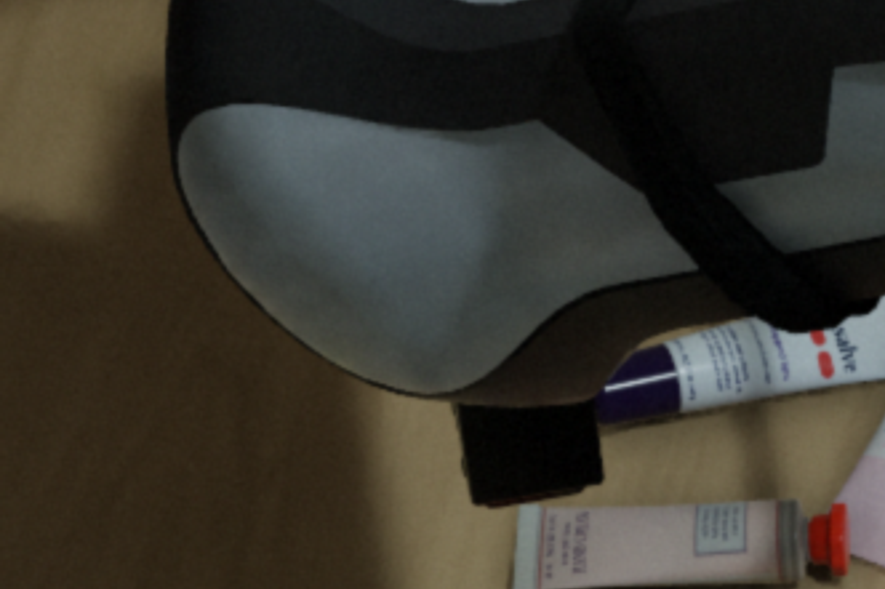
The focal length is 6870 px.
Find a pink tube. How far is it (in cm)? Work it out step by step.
Location: (585, 531)
Edge pixels: (514, 550), (807, 544)
Size in pixels = √((807 − 514)² + (550 − 544)²) = 293 px
Physical size ≈ 7.2 cm
Distance = focal length × physical size ÷ size in pixels = 6870 × 7.2 ÷ 293 = 168.8 cm
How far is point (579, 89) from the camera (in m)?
1.073
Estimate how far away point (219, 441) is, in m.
1.684
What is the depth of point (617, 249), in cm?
109.6
